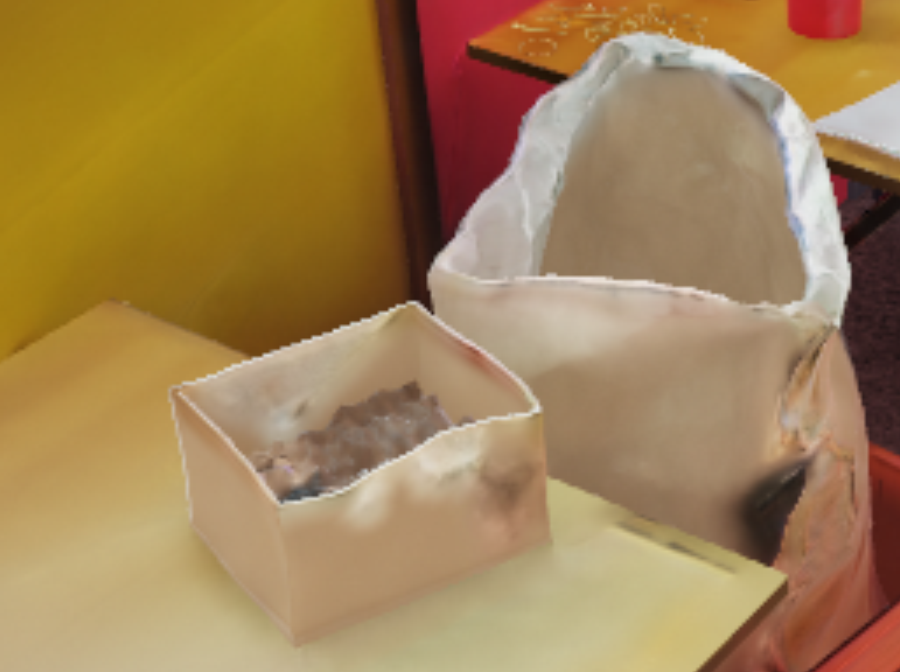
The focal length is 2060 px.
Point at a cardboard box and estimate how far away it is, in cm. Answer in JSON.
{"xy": [372, 572], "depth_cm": 126.1}
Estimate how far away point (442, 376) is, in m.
1.382
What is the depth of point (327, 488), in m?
1.313
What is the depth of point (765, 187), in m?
1.668
